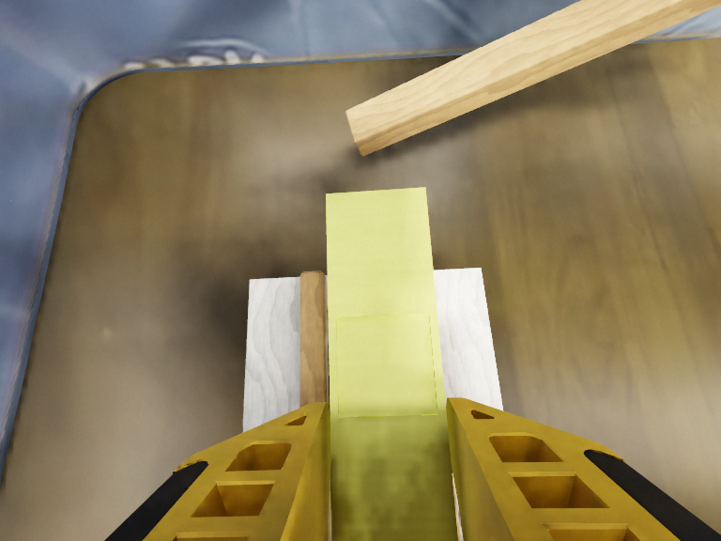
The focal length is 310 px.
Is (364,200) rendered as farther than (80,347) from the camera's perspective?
No

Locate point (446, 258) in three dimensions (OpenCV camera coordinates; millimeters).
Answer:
(55, -7, 199)

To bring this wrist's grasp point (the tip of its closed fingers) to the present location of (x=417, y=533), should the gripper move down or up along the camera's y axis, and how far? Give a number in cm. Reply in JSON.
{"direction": "down", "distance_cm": 2.2}

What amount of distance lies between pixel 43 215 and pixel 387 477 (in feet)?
0.830

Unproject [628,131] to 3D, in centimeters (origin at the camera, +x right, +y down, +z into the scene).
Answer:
(19.0, -9.8, 22.1)

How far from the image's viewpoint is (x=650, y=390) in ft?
0.578

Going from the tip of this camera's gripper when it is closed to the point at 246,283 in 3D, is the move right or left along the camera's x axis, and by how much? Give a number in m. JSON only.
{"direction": "left", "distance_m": 0.080}

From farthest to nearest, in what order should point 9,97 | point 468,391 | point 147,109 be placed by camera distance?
1. point 147,109
2. point 9,97
3. point 468,391

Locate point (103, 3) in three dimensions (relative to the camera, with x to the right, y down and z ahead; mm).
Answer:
(-156, -162, 189)

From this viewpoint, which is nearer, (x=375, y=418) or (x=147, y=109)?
(x=375, y=418)

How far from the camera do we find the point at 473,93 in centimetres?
11.2

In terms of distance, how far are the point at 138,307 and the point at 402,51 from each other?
0.254m

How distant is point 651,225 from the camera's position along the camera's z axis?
0.202 m

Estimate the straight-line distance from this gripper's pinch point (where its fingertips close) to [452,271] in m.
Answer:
0.067

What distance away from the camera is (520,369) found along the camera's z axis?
0.592 feet

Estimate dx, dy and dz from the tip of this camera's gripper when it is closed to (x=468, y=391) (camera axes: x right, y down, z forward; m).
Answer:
(0.034, 0.006, 0.031)

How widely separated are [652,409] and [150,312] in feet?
0.976

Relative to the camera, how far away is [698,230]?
7.91 inches

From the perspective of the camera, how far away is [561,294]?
0.191m

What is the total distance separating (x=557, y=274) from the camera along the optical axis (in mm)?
195

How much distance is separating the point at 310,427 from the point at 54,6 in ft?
0.934

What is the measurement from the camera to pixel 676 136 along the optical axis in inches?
8.65

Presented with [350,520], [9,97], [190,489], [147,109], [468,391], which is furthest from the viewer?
[147,109]

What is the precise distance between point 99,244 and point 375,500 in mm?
229

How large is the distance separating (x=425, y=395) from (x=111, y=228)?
0.231m

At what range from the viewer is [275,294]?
13.3 centimetres

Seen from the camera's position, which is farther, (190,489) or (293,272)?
(293,272)
